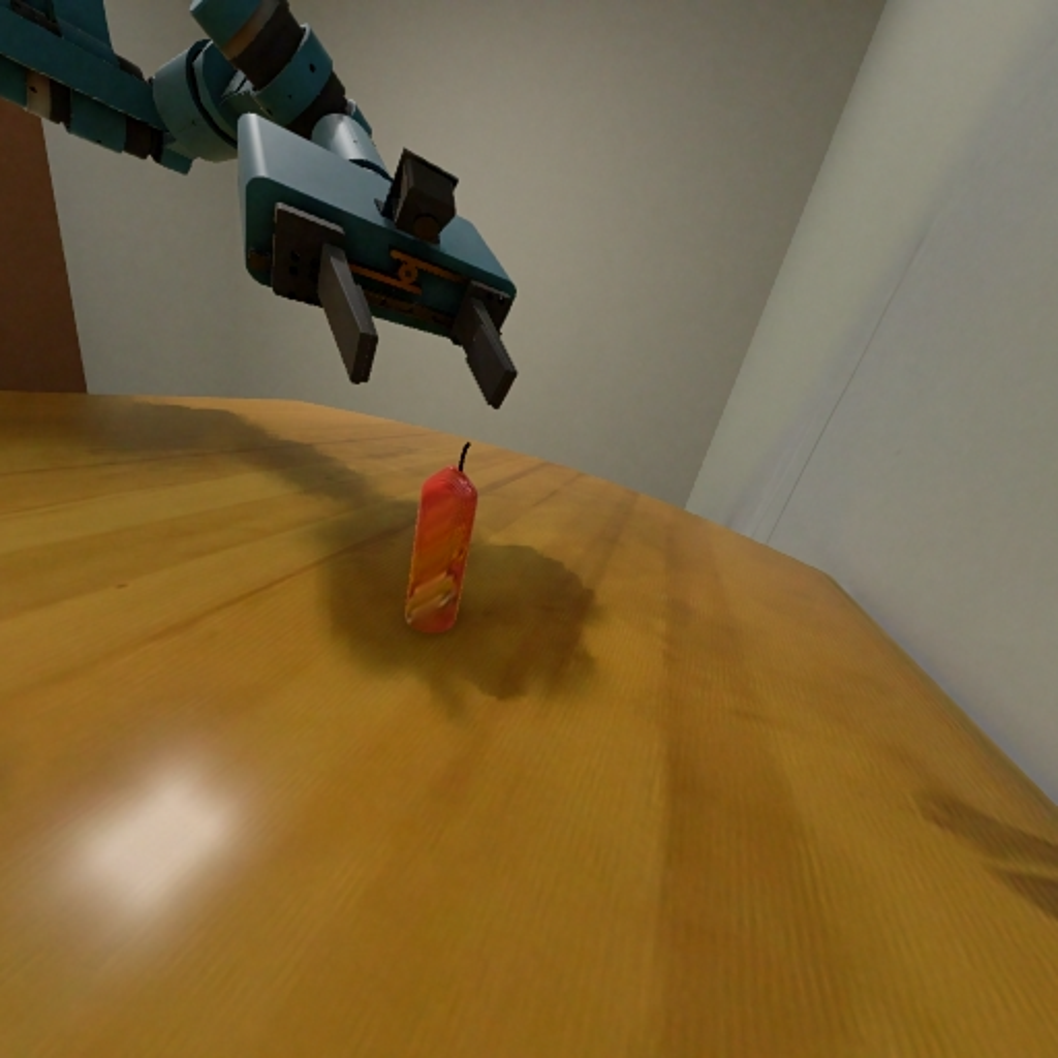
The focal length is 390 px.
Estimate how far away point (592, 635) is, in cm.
22.3
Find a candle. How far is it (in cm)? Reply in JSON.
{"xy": [451, 486], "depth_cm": 16.8}
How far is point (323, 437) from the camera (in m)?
0.483
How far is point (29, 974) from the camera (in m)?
0.075
